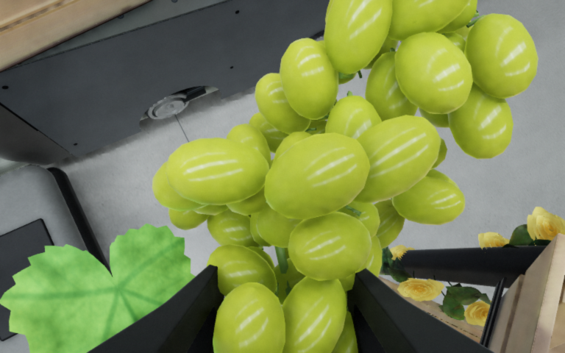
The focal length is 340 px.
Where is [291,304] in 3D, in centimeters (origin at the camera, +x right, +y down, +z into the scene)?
(0.2, 3.3, 8.8)

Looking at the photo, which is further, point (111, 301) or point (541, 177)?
point (541, 177)

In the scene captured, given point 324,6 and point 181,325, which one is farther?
point 324,6

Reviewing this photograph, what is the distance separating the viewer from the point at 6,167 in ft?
2.81

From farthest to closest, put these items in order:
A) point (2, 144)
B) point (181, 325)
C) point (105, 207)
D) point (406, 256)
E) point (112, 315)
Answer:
point (105, 207)
point (2, 144)
point (406, 256)
point (112, 315)
point (181, 325)

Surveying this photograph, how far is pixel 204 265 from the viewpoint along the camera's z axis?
37.97 inches

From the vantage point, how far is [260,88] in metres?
0.11

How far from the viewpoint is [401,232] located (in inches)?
43.64

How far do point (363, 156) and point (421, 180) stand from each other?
0.195ft

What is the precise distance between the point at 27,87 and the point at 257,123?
632 mm

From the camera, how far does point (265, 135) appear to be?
14.2cm

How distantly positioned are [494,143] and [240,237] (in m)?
0.10

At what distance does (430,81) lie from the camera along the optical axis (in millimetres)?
84

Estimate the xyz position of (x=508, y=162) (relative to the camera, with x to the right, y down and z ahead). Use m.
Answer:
(0.846, -0.051, 1.258)

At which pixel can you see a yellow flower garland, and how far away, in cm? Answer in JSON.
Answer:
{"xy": [463, 293], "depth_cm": 35.5}

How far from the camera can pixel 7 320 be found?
0.67 meters

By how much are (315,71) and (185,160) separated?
0.142 feet

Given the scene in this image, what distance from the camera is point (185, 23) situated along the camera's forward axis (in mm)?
634
